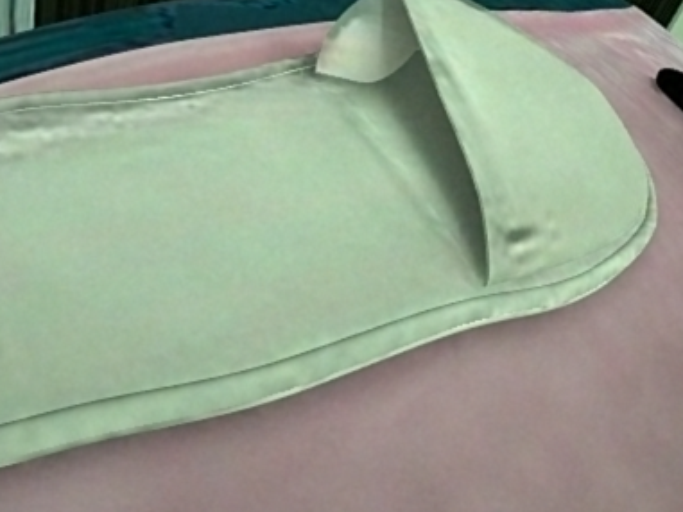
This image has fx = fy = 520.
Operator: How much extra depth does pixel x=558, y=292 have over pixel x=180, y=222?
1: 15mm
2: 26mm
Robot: 2: 26mm
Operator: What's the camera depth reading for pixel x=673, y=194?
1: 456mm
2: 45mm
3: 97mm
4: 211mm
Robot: 4: 211mm
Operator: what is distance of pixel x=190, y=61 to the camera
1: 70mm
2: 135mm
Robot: 2: 135mm
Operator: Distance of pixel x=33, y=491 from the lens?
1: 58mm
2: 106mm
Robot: 1: 58mm
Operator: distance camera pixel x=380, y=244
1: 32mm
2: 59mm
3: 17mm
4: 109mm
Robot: 4: 109mm
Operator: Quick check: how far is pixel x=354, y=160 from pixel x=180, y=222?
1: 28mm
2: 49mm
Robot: 2: 49mm
